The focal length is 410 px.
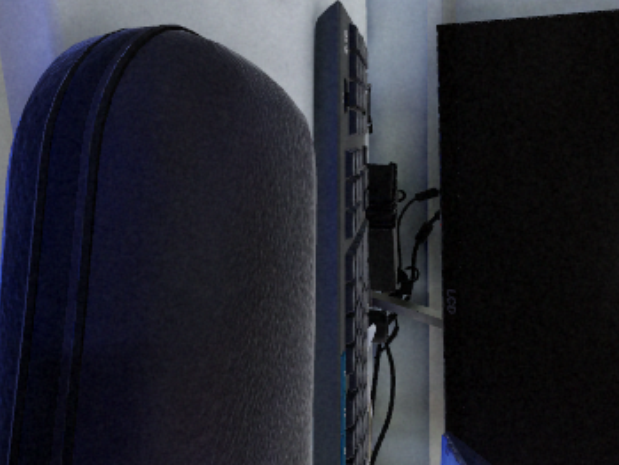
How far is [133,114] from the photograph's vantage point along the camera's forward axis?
0.047 metres

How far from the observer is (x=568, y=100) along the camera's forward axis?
35.1 cm

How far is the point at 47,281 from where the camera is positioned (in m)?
0.050

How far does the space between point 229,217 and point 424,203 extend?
477 mm

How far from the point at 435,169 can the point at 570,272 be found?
16.5cm

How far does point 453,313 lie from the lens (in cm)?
44.4

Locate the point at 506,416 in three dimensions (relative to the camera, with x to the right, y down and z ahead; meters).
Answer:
(0.189, 0.159, 0.469)

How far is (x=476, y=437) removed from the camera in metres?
0.484

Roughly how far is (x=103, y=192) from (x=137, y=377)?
0.071ft

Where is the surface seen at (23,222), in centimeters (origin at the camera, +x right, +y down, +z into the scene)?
(-3.6, -0.3, 5.1)

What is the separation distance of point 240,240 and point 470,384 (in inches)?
17.91

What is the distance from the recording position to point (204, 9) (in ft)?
0.358

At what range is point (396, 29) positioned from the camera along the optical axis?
17.22 inches

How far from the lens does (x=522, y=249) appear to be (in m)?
0.408

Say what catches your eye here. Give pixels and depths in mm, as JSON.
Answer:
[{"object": "black storage case", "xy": [183, 336], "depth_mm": 56}]
